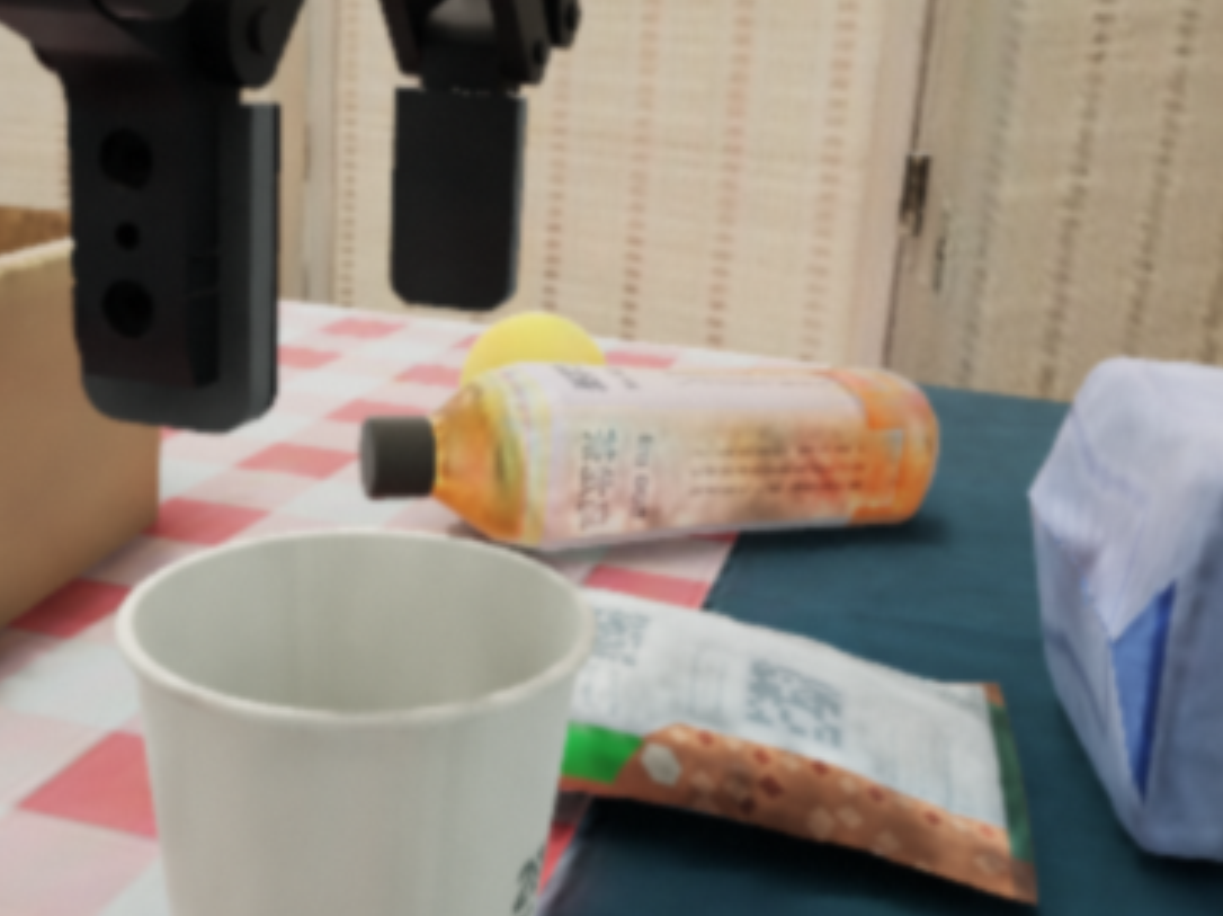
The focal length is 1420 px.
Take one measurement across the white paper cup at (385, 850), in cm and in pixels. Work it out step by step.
True size ~ 5.8 cm
Edge pixels: (166, 889), (550, 822)
Size in the image = sqrt((550 - 166)**2 + (889 - 822)**2) = 390 px
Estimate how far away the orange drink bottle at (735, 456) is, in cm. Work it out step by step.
True size ~ 18.7 cm
Edge pixels: (435, 456), (939, 456)
Size in the image = 939 - 435 = 504 px
Distance from the camera = focal length * true size / size in the image = 1420 * 18.7 / 504 = 52.7 cm
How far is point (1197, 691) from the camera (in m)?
0.306
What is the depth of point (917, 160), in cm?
77.9
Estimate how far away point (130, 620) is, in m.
0.211
